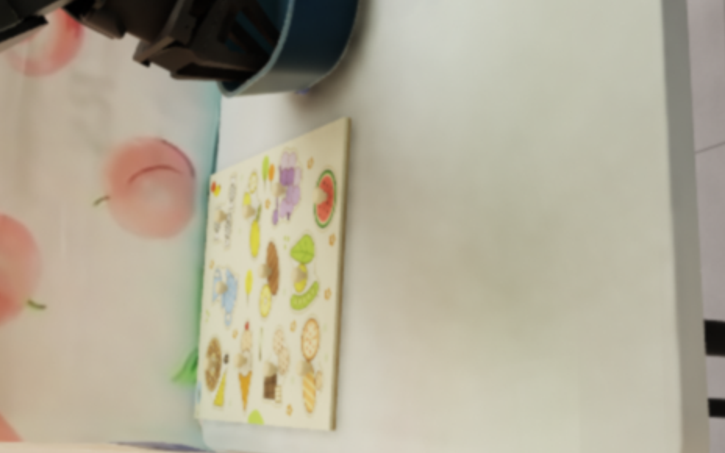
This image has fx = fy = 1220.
Operator: How much deeper does pixel (x=486, y=27) sit in the image than pixel (x=672, y=191)? No need to be exact. Reply in plain English.
Robot: With pixel (x=672, y=191) set to zero depth, pixel (x=486, y=27) sits at 16 cm.
Operator: What depth does the camera see the wooden puzzle board located at (x=317, y=156) at? No need to be exact. Reply in plain English.
Robot: Measured from the camera, the wooden puzzle board located at (x=317, y=156) is 91 cm away.
Operator: From the camera, how far is pixel (x=385, y=405)? No need to be exact. Reply in plain English.
Robot: Looking through the camera, pixel (x=385, y=405) is about 78 cm away.
Operator: What is the depth value of pixel (x=542, y=91)? No need to be exact. Reply in plain English.
Robot: As far as I can tell, pixel (x=542, y=91) is 65 cm from the camera.
Operator: Distance of pixel (x=394, y=314) from the lens? No need to be exact. Reply in plain English.
Robot: In camera coordinates, pixel (x=394, y=314) has a depth of 78 cm.
Operator: Could you figure out which of pixel (x=399, y=53) and pixel (x=249, y=247) is farther away? Reply in plain English.
Robot: Checking pixel (x=399, y=53) against pixel (x=249, y=247), the farther from the camera turns out to be pixel (x=249, y=247).
